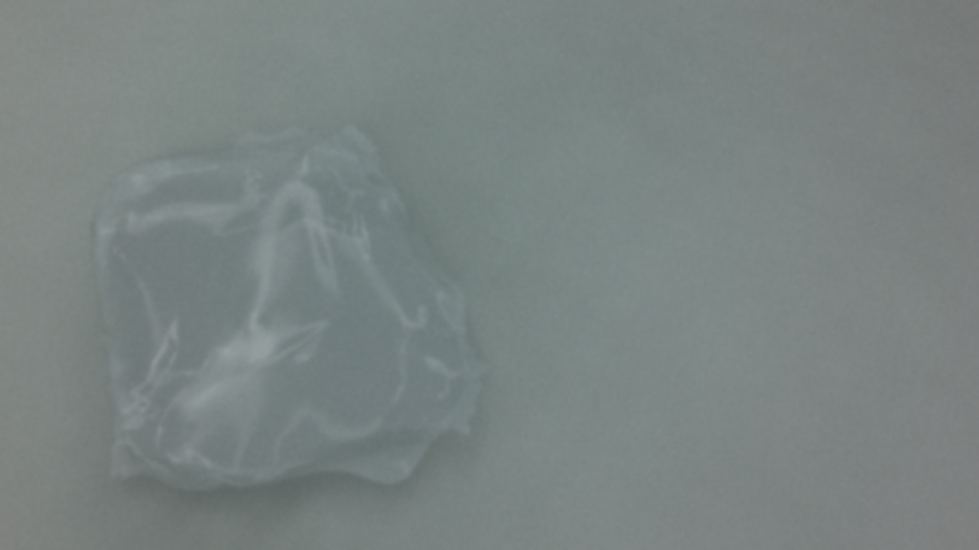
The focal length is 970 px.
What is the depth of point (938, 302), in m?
0.367
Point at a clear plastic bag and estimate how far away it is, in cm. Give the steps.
Location: (331, 337)
Edge pixels: (99, 327), (463, 293)
Size in the image = sqrt((463 - 99)^2 + (327 - 293)^2) = 366 px
Physical size: about 11.4 cm
Depth = focal length * physical size / size in the image = 970 * 11.4 / 366 = 30.2 cm
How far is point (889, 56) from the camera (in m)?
0.503
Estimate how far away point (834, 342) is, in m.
0.346
